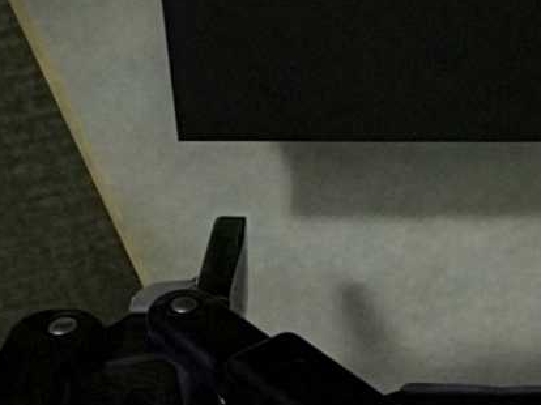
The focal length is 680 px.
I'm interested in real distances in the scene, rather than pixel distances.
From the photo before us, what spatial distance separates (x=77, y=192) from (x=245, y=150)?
608mm

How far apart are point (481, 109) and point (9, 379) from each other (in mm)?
109

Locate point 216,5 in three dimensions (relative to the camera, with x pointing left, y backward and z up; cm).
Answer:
(1.1, -13.7, 4.0)

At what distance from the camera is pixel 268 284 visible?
25.1 cm

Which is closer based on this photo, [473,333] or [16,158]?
[473,333]

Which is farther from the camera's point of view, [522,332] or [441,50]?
[522,332]

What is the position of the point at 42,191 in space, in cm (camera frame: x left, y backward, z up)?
(25.6, -78.7, 1.3)

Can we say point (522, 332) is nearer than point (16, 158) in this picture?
Yes

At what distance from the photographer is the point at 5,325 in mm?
923

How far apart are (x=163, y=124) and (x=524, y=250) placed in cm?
13.3

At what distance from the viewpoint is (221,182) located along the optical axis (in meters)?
0.223

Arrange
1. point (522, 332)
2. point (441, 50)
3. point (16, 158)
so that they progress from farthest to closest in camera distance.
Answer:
point (16, 158) > point (522, 332) > point (441, 50)

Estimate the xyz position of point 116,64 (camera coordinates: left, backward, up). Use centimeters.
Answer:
(4.4, -19.9, 4.0)

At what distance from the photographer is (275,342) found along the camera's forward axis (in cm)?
9.7

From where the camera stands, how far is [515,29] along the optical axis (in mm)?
138

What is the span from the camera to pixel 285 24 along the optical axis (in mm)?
139

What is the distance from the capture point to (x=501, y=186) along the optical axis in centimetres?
22.1

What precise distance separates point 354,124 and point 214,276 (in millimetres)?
49

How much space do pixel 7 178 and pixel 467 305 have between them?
640mm

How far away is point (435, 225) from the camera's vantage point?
0.232 metres

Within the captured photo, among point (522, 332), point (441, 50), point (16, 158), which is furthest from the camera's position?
point (16, 158)

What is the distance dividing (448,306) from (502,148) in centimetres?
7.2

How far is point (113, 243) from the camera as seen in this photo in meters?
0.832
